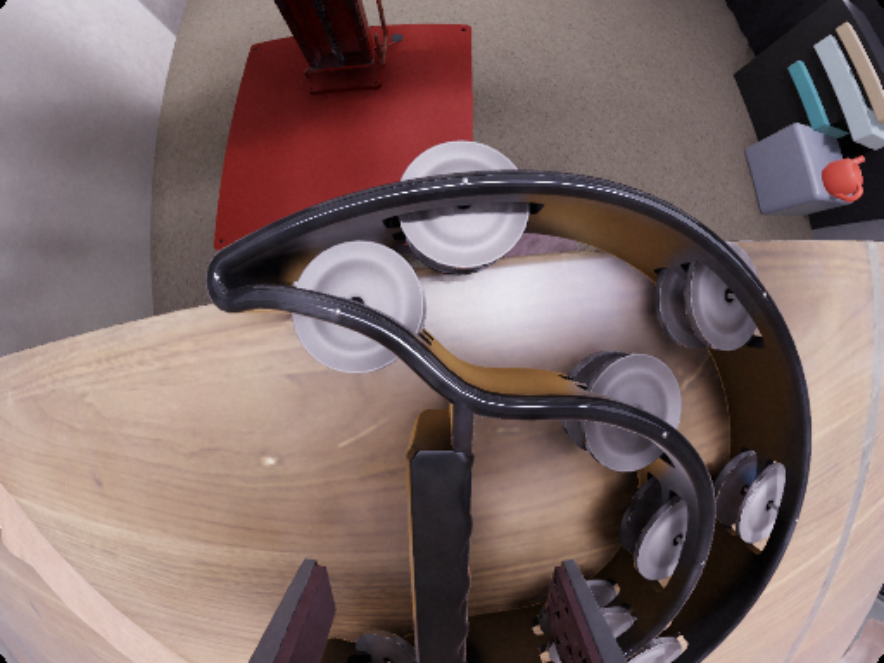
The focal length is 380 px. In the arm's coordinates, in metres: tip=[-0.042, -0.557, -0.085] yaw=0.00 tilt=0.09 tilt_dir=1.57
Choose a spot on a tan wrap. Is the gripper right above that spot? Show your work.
Tan wrap: pixel (170, 656)
Going straight down, the gripper lands at: (438, 585)
Offset right in the image ~ -0.186 m
Offset up in the image ~ -0.155 m
Image right, in the arm's axes = (cos(yaw), sin(yaw)) = (cos(0.00), sin(0.00)) = (1.000, 0.000)
Image up, in the arm's axes = (-sin(yaw), cos(yaw)) = (0.000, 1.000)
Move = offset right * image right + offset up * image up = -0.186 * (1.000, 0.000) + (-0.155) * (0.000, 1.000) = (-0.186, -0.155) m
Target = tip + move = (-0.042, -0.557) + (-0.186, -0.155) = (-0.228, -0.712) m
Distance to move = sqrt((-0.186)**2 + (-0.155)**2) = 0.242 m
Lined up (within 0.02 m)? 0.242 >= 0.02, so no
